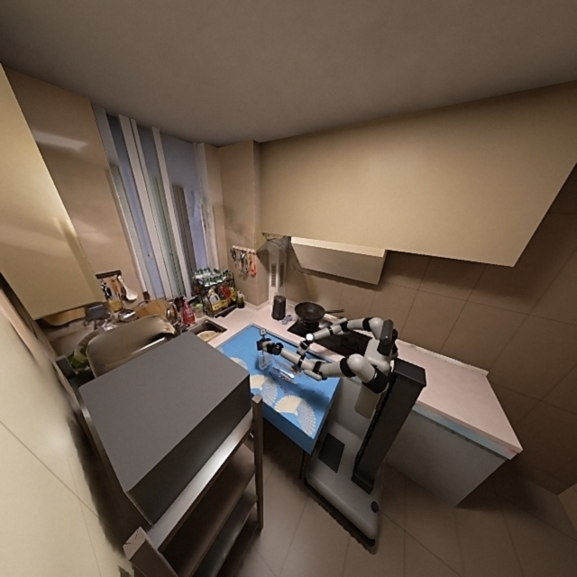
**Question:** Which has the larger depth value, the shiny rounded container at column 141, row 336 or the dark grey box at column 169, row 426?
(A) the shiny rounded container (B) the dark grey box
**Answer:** (A)

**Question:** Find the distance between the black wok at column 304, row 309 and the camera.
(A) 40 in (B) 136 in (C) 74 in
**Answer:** (C)

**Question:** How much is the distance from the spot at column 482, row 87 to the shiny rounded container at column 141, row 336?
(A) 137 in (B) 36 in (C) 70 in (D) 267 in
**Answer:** (C)

